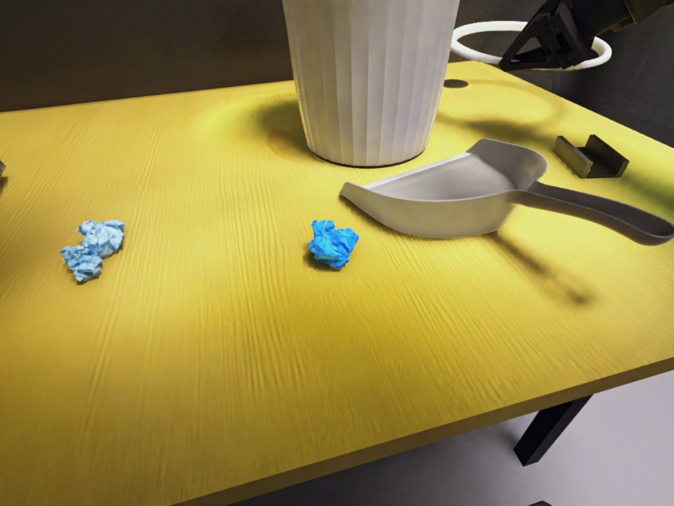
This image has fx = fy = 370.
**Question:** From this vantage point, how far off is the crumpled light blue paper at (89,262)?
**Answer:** 14.1 inches

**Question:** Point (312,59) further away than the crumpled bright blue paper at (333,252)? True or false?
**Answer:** true

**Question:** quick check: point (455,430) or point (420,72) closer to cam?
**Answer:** point (455,430)

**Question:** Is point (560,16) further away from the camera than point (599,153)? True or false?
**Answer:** false

